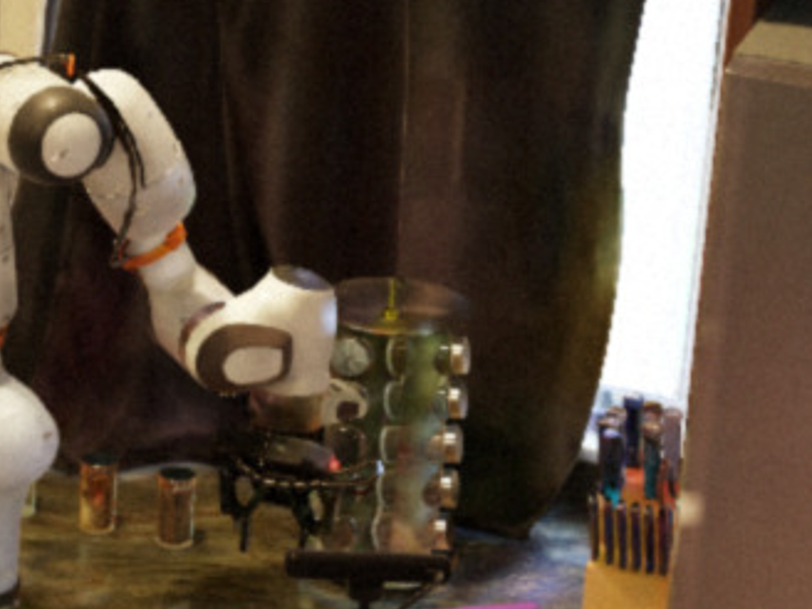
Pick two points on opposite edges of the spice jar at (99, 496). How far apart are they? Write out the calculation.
True span ≈ 10.0 cm
Edge pixels: (99, 453), (99, 534)
Span in pixels = 534 - 453 = 81 px
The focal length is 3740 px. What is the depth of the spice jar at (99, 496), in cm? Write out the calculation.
Depth = focal length · true span / span in pixels = 3740 · 10.0 / 81 = 461.7 cm
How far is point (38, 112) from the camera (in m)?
3.798
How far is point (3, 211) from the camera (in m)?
3.868
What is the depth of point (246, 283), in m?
4.738
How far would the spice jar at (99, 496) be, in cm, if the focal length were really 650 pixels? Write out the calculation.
Depth = focal length · true span / span in pixels = 650 · 10.0 / 81 = 80.2 cm
